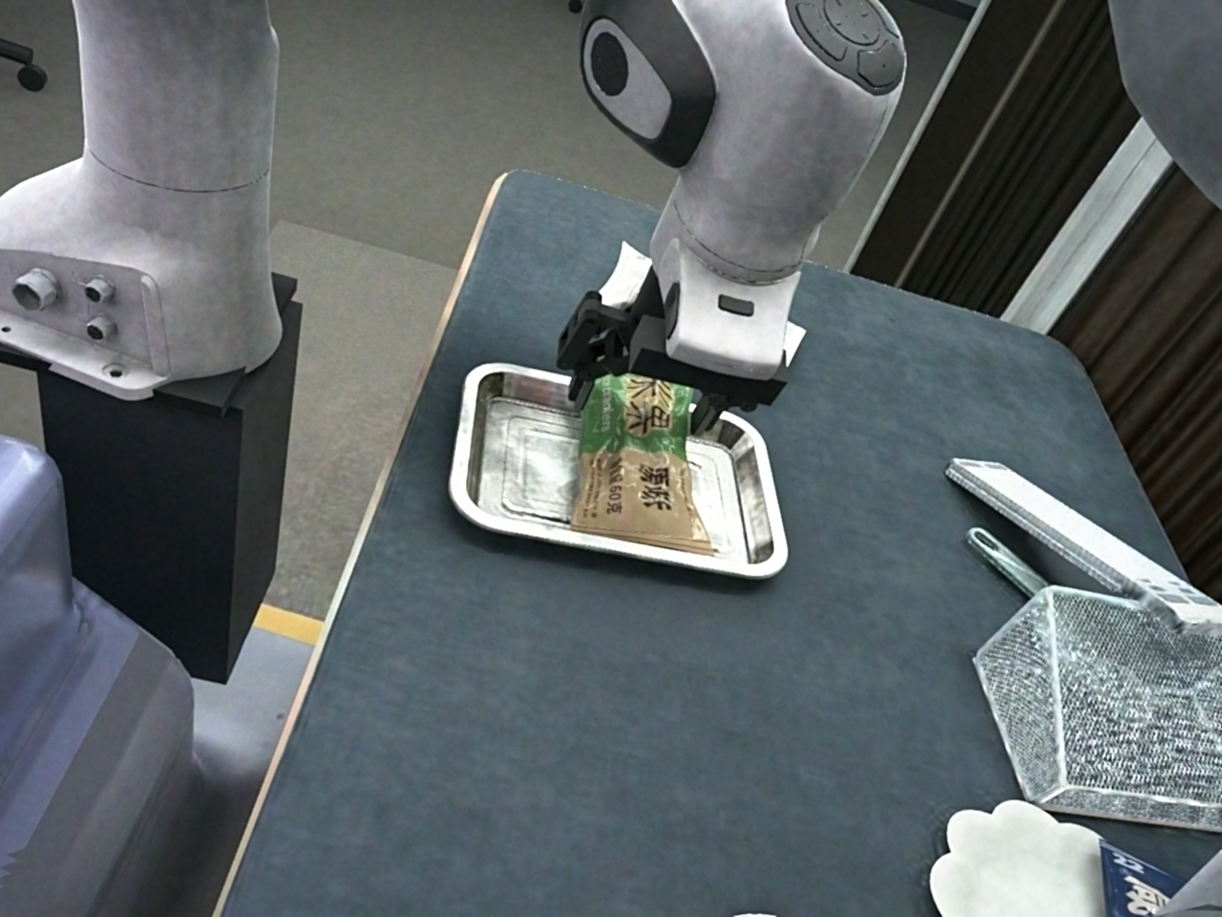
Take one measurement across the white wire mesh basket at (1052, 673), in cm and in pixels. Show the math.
True span ≈ 14.7 cm
Edge pixels: (1088, 815), (1116, 597)
Span in the image = √((1116 − 1088)² + (815 − 597)²) = 220 px
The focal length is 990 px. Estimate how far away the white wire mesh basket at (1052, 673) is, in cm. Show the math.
Depth = focal length × true span / span in the image = 990 × 14.7 / 220 = 66.2 cm
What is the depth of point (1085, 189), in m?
1.112
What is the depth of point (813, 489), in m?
0.805
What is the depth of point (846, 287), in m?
1.091
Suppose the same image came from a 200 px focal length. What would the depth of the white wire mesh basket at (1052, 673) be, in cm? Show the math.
Depth = focal length × true span / span in the image = 200 × 14.7 / 220 = 13.4 cm
